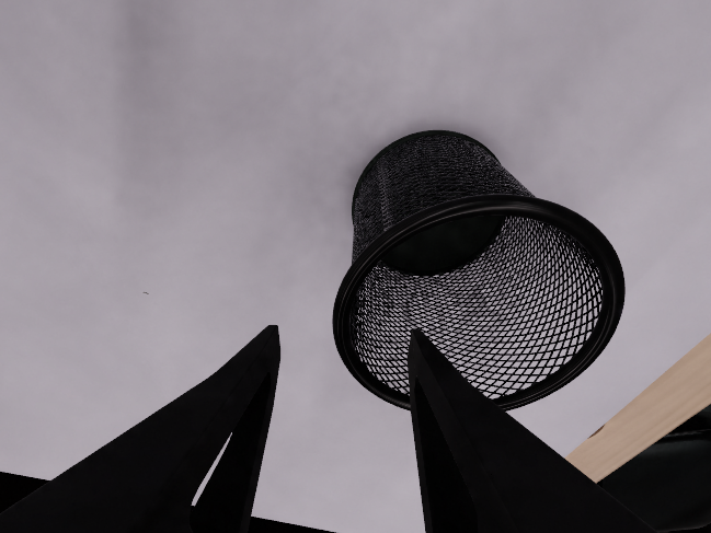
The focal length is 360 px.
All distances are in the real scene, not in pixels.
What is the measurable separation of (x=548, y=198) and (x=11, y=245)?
1.041 feet

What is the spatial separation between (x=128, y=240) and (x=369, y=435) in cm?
24.3

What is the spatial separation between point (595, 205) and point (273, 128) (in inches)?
6.99

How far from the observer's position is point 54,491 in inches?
1.96

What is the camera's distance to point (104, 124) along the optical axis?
0.179 metres

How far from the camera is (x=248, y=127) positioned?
17.8 cm

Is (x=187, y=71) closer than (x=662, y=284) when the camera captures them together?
Yes

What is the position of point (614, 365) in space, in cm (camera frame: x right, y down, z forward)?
(18.7, 7.1, 26.3)

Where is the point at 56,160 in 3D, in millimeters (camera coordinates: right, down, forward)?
(-160, -57, 189)

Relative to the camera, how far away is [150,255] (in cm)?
22.0

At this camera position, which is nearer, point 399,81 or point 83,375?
point 399,81

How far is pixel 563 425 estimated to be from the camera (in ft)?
0.986

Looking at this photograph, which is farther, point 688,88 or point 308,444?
point 308,444

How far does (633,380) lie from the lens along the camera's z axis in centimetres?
27.1

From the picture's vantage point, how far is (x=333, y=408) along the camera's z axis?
297mm

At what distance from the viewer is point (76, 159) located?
18.9 centimetres

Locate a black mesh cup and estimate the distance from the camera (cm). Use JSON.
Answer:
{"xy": [427, 224], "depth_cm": 9.6}

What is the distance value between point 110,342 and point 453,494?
26.4 cm
